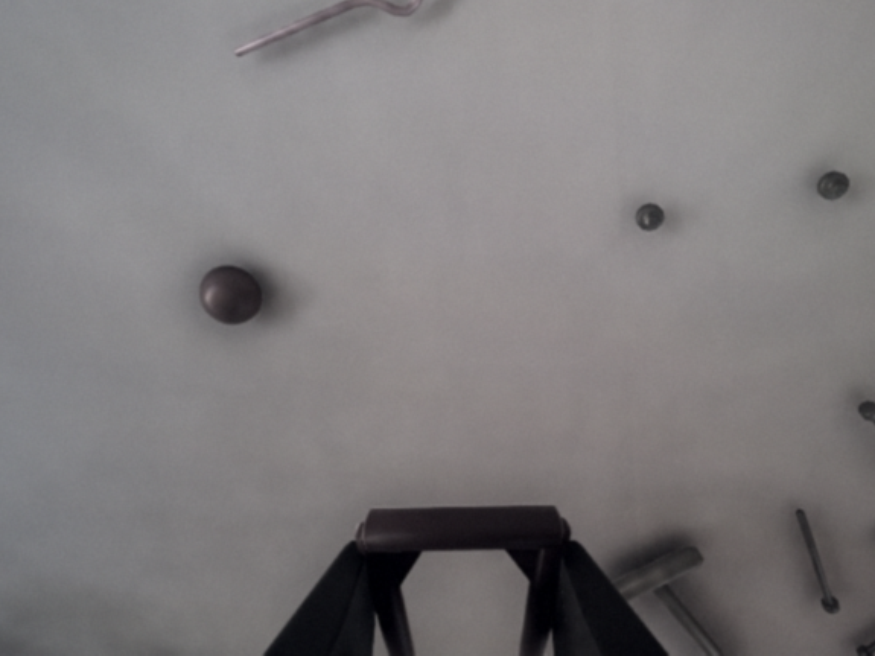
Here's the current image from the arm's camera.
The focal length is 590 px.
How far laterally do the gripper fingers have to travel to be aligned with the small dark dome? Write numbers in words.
Left thirty-seven millimetres.
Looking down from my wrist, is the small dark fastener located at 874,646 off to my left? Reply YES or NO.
NO.
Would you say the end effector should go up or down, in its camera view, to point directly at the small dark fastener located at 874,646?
Down.
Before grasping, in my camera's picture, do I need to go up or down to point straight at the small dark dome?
Up.
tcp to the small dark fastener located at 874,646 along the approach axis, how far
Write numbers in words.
Twenty-four millimetres.
